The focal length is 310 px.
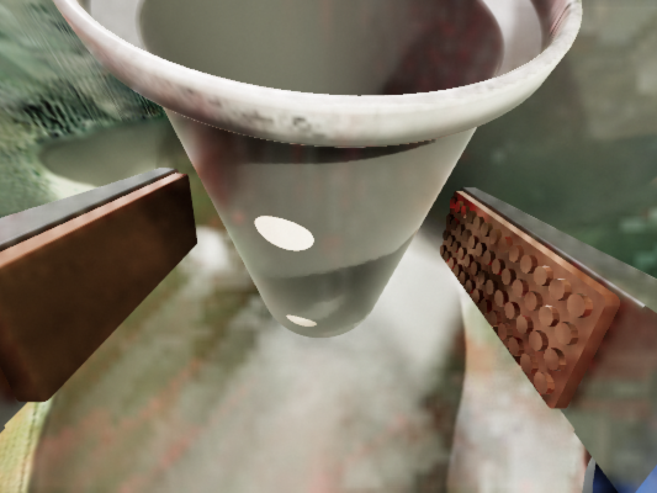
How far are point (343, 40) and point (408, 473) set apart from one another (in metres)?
0.177

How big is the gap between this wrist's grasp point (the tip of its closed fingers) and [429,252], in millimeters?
116

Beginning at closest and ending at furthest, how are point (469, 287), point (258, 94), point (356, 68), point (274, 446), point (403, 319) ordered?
point (258, 94), point (469, 287), point (356, 68), point (274, 446), point (403, 319)

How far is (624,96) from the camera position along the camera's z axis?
9.5cm

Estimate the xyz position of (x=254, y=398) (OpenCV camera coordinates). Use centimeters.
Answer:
(-3.5, 7.5, 15.6)

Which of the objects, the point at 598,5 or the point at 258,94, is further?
the point at 598,5

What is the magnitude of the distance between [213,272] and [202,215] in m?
0.042

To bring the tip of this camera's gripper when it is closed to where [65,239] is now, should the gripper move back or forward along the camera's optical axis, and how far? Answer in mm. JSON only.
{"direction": "back", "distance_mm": 51}

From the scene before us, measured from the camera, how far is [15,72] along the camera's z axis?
0.131 meters

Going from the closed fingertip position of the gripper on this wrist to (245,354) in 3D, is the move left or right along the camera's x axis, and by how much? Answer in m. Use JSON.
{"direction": "left", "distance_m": 0.041}

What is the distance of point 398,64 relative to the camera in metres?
0.093

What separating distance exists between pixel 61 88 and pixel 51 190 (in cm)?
4.8

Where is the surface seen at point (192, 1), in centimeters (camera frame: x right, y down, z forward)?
(-3.0, -5.4, 7.2)

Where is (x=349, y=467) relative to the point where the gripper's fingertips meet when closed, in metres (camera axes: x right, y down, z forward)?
(0.012, 0.114, 0.045)

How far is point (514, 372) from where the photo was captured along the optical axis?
16.2 cm

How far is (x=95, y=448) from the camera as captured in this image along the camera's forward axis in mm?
147

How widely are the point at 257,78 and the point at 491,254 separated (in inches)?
3.35

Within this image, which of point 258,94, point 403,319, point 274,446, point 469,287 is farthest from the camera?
point 403,319

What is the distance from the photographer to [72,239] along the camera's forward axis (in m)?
0.048

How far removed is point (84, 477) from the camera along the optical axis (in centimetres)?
14.2

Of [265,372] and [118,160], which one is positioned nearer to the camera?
[265,372]

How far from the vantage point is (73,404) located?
15.4 centimetres

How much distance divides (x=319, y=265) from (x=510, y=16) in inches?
2.58

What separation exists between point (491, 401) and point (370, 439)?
0.065 m

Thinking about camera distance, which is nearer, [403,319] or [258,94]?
[258,94]

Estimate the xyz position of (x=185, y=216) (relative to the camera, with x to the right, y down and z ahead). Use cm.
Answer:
(-3.7, -0.8, 8.4)

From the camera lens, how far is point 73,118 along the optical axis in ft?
0.510
